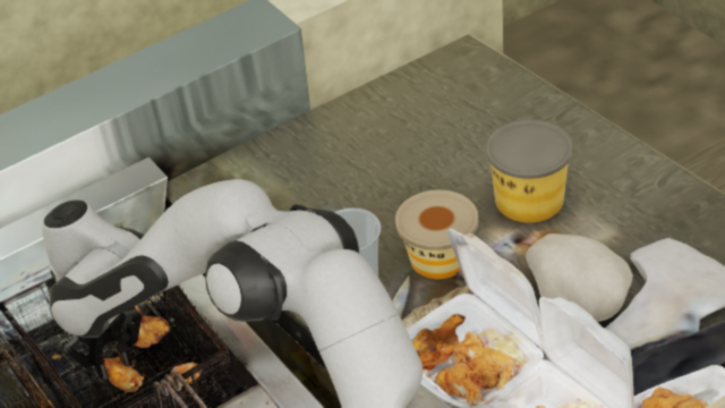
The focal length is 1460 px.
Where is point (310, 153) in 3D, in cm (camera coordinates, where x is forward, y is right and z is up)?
(282.7, -10.0, 9.7)

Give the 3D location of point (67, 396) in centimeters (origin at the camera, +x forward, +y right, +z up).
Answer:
(230.8, -46.6, -30.3)

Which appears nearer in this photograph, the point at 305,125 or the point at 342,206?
the point at 342,206

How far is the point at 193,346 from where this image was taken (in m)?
2.482

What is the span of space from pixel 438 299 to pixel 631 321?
322mm

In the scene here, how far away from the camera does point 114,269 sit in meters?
2.025

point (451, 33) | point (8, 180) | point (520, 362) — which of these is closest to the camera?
point (520, 362)

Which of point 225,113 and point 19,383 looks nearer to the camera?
point 19,383

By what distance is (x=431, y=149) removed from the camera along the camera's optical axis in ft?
9.213

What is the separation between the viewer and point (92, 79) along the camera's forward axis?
107.29 inches

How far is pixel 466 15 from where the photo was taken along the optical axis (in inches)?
120.85

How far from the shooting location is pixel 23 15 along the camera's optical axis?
3.473 metres

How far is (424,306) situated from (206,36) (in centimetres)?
71.6

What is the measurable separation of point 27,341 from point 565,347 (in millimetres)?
873

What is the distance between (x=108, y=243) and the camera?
7.082ft

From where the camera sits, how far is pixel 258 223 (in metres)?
1.899

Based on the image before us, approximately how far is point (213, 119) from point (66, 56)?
37.72 inches
